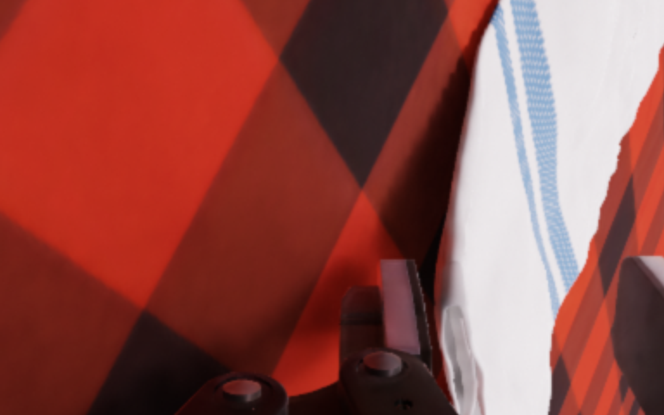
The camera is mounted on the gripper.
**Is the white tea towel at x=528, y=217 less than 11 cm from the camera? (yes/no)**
No.

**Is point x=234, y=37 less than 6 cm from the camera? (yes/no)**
No.

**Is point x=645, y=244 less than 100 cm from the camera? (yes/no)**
Yes.

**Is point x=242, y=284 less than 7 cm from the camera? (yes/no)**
No.

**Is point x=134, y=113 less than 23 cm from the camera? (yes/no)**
Yes.

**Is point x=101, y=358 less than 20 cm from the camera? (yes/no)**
Yes.

